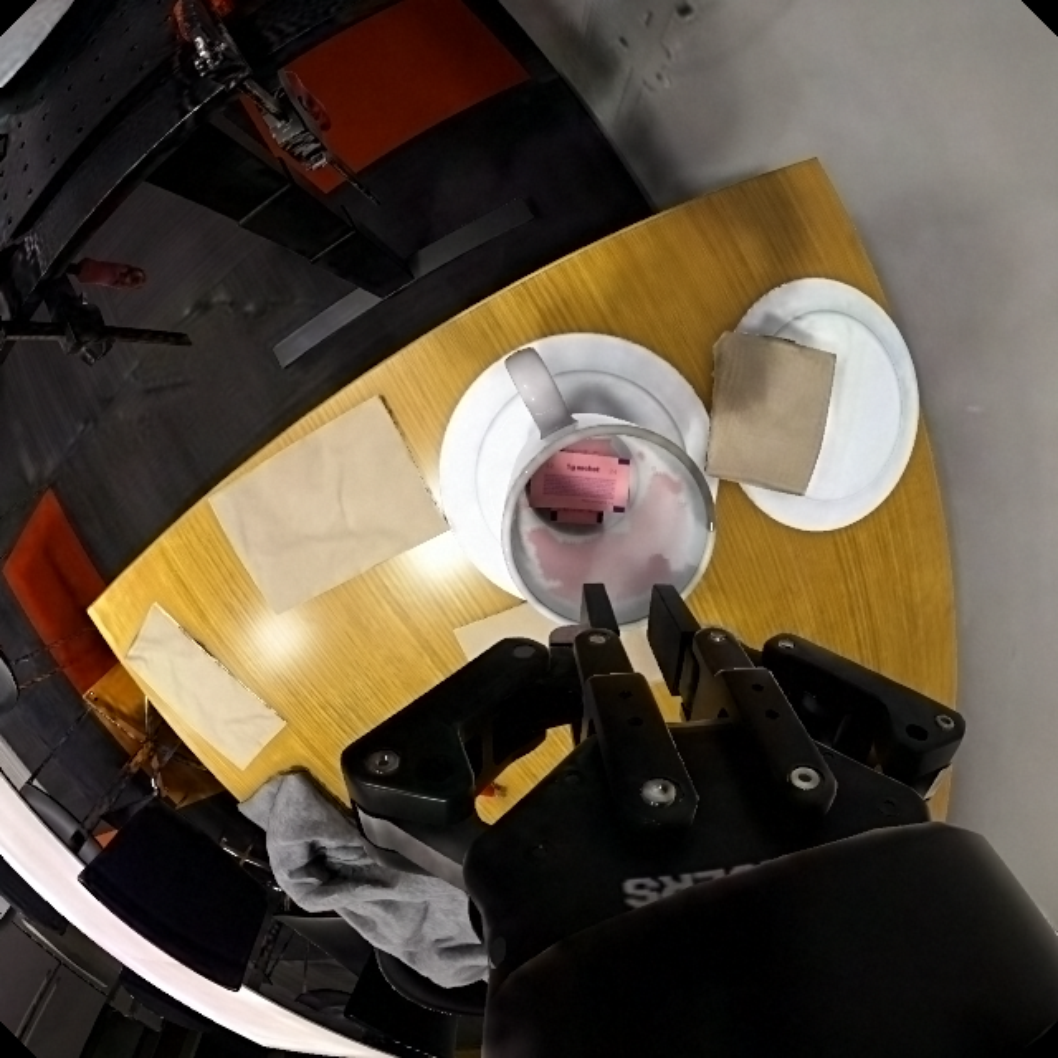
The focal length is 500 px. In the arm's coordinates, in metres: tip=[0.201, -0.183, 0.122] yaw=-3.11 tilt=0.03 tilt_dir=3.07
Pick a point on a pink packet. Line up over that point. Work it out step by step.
Pink packet: pixel (579, 470)
Going straight down, the gripper lands at: (579, 504)
Gap right in the picture: about 0.000 m
Gap up in the picture: about 0.021 m
Picture right, in the arm's axes = (cos(yaw), sin(yaw)) = (cos(-3.11), sin(-3.11)) = (-1.000, -0.032)
Picture up, in the arm's axes = (-sin(yaw), cos(yaw)) = (0.032, -1.000)
Move = gap right * picture right + gap up * picture up = 0.000 * (-1.000, -0.032) + 0.021 * (0.032, -1.000) = (0.001, -0.021) m
New position = tip + move = (0.201, -0.183) + (0.001, -0.021) = (0.202, -0.204) m
Length of the move = sqrt(0.001^2 + (-0.021)^2) = 0.021 m
Lined up before the move (within 0.02 m)? 0.021 >= 0.02, so no
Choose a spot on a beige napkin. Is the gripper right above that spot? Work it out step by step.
Beige napkin: pixel (357, 473)
Going straight down, the gripper lands at: (579, 504)
Gap right in the picture: about -0.146 m
Gap up in the picture: about 0.015 m
Picture right, in the arm's axes = (cos(yaw), sin(yaw)) = (cos(-3.11), sin(-3.11)) = (-1.000, -0.032)
Picture up, in the arm's axes = (-sin(yaw), cos(yaw)) = (0.032, -1.000)
Move = gap right * picture right + gap up * picture up = -0.146 * (-1.000, -0.032) + 0.015 * (0.032, -1.000) = (0.146, -0.010) m
New position = tip + move = (0.201, -0.183) + (0.146, -0.010) = (0.347, -0.193) m
Length of the move = sqrt(0.146^2 + (-0.010)^2) = 0.146 m
Lined up (within 0.02 m)? 0.146 >= 0.02, so no
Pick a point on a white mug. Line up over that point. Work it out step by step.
White mug: pixel (559, 562)
Going straight down, the gripper lands at: (579, 504)
Gap right in the picture: about -0.015 m
Gap up in the picture: about -0.021 m
Picture right, in the arm's axes = (cos(yaw), sin(yaw)) = (cos(-3.11), sin(-3.11)) = (-1.000, -0.032)
Picture up, in the arm's axes = (-sin(yaw), cos(yaw)) = (0.032, -1.000)
Move = gap right * picture right + gap up * picture up = -0.015 * (-1.000, -0.032) + (-0.021) * (0.032, -1.000) = (0.014, 0.021) m
New position = tip + move = (0.201, -0.183) + (0.014, 0.021) = (0.215, -0.162) m
Length of the move = sqrt(0.014^2 + 0.021^2) = 0.025 m
Lined up before the move (within 0.02 m)? 0.025 >= 0.02, so no
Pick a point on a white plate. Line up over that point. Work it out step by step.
White plate: pixel (885, 381)
Going straight down, the gripper lands at: (579, 504)
Gap right in the picture: about 0.233 m
Gap up in the picture: about 0.098 m
Picture right, in the arm's axes = (cos(yaw), sin(yaw)) = (cos(-3.11), sin(-3.11)) = (-1.000, -0.032)
Picture up, in the arm's axes = (-sin(yaw), cos(yaw)) = (0.032, -1.000)
Move = gap right * picture right + gap up * picture up = 0.233 * (-1.000, -0.032) + 0.098 * (0.032, -1.000) = (-0.230, -0.105) m
New position = tip + move = (0.201, -0.183) + (-0.230, -0.105) = (-0.029, -0.288) m
Length of the move = sqrt((-0.230)^2 + (-0.105)^2) = 0.253 m
Lined up before the move (within 0.02 m)? 0.253 >= 0.02, so no
